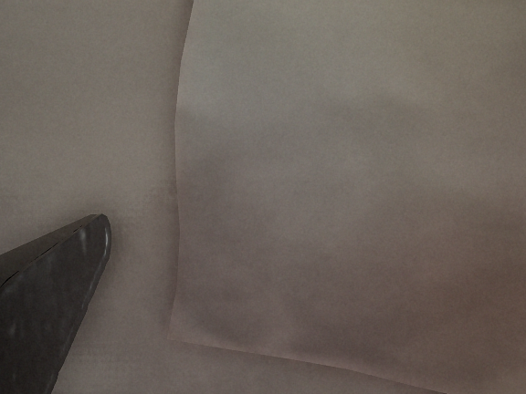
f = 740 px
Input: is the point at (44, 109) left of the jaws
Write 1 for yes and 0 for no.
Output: 1
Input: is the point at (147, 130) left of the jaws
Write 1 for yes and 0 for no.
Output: 1
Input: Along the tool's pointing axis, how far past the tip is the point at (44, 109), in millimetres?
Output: 9mm
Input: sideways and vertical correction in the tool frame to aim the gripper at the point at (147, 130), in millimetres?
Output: left: 48mm / up: 10mm
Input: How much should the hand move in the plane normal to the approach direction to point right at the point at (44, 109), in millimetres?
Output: left: 68mm / up: 14mm
